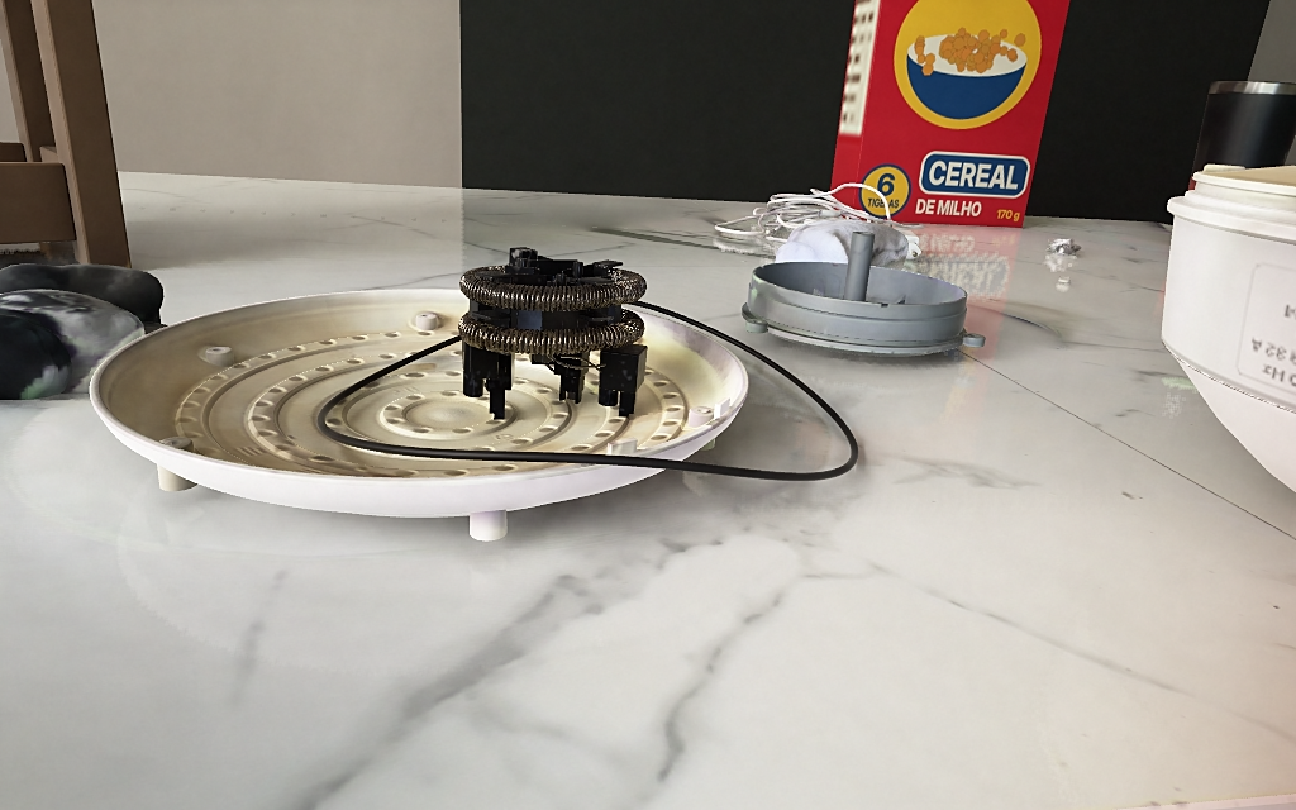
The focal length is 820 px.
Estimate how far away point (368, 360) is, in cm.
31.4
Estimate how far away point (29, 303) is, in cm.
27.9
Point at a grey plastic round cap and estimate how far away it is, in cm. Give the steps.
Position in the image: (834, 322)
Edges: (749, 285), (966, 300)
Span in pixels = √((966 − 749)² + (300 − 285)²) = 218 px
True span ≈ 10.2 cm
Distance = focal length × true span / span in pixels = 820 × 10.2 / 218 = 38.4 cm
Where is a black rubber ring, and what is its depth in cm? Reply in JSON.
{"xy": [690, 467], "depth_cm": 20.0}
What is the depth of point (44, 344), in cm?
26.8
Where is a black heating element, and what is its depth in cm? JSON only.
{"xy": [522, 296], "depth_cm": 23.6}
